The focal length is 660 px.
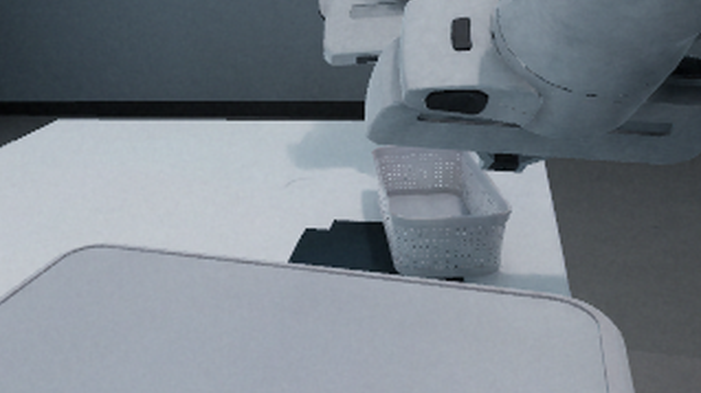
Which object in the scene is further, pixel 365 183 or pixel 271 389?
pixel 365 183

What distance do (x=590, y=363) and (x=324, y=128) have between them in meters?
0.743

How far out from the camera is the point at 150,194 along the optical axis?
2.475ft

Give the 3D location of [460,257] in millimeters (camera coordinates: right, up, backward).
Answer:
(83, -48, -555)

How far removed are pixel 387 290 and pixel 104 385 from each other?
126mm

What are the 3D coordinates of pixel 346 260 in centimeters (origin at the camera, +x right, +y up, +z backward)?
(-0.8, -5.5, -59.5)

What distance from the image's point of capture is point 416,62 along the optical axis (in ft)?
1.172

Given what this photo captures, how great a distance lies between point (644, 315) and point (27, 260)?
1.678m

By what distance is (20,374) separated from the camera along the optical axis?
0.804 feet

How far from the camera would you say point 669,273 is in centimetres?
208.4

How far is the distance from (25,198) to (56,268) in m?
0.500

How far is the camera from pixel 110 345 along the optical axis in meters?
0.262

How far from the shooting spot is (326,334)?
0.884ft

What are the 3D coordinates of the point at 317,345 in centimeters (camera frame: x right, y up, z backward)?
(-1.5, -5.8, -26.3)

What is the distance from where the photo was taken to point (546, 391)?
23.9 centimetres

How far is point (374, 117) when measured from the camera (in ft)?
1.331

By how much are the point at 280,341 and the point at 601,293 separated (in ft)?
6.142

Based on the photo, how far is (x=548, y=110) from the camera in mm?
349

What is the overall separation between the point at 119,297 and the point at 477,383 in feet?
0.524
